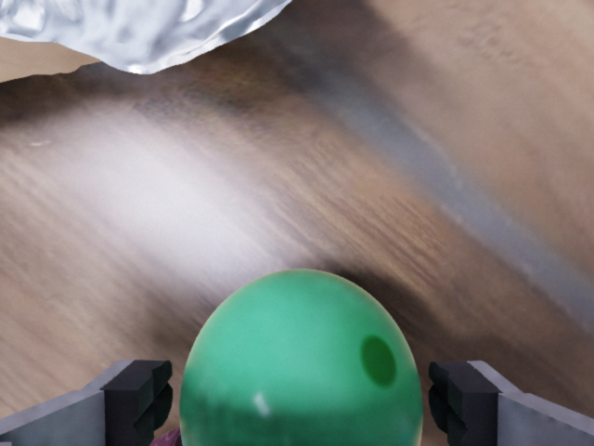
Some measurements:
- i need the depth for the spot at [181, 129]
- 12.2cm
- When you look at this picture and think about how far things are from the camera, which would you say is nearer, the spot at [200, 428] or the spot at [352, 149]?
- the spot at [200, 428]
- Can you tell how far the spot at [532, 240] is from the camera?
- 12.1cm
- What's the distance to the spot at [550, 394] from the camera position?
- 12.1cm
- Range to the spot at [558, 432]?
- 5.5cm
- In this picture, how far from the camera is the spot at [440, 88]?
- 12.0cm
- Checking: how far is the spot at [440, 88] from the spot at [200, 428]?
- 14.7cm
